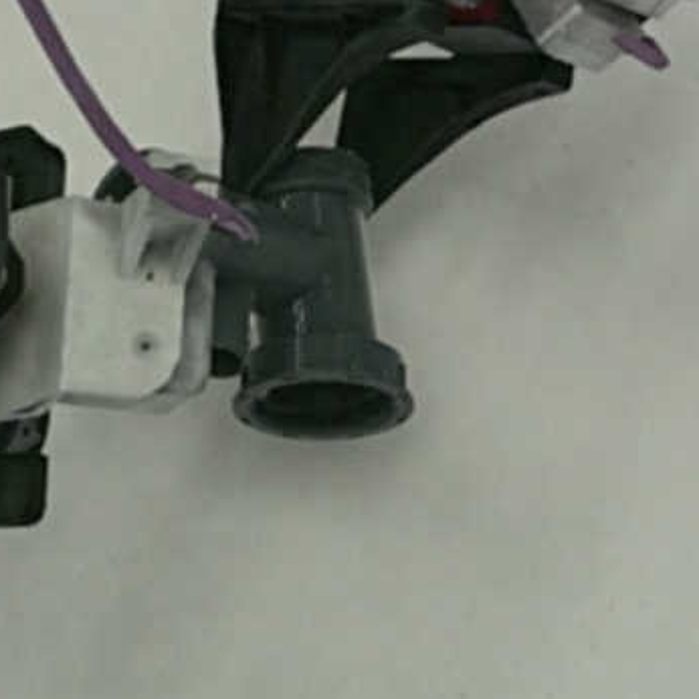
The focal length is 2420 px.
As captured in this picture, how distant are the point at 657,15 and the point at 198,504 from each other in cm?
29.0

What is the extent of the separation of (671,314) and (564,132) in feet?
0.32

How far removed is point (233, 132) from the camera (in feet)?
3.12

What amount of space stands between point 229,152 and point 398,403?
11.9 cm

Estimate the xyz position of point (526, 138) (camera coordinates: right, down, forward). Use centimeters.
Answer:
(8.1, -9.6, 110.1)

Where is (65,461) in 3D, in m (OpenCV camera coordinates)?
(-0.119, 0.047, 1.021)

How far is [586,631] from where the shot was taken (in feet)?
3.40

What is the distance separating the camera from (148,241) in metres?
0.68

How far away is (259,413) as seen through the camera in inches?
37.52

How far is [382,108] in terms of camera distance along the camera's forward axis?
994 mm

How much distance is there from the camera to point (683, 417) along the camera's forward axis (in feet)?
3.52

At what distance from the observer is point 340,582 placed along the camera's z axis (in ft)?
3.36

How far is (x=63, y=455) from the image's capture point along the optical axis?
3.353 ft

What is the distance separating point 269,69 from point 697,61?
10.85 inches
